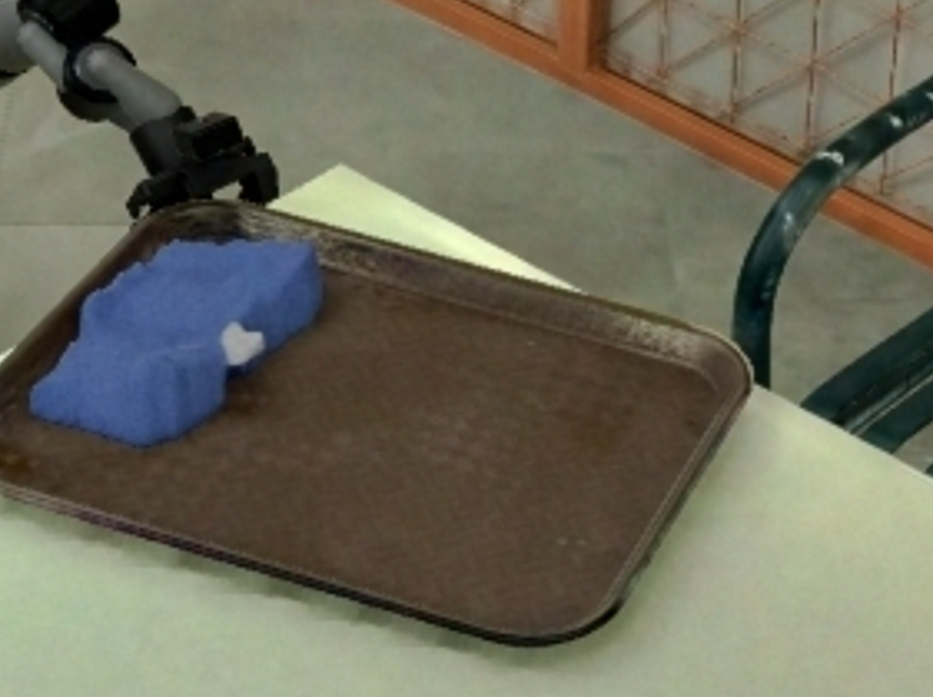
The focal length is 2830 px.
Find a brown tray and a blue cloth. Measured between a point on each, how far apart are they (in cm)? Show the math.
Brown tray: at (532, 496), depth ≈ 167.4 cm
Blue cloth: at (151, 376), depth ≈ 167.1 cm
Gap in the image plane ≈ 23.6 cm
Depth gap = 167.4 - 167.1 = 0.3 cm
Distance = sqrt(gap in the image plane^2 + depth gap^2) = sqrt(23.6^2 + 0.3^2) = 23.6 cm
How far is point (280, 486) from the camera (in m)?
1.659
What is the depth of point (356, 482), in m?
1.668
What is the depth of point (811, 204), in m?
2.233
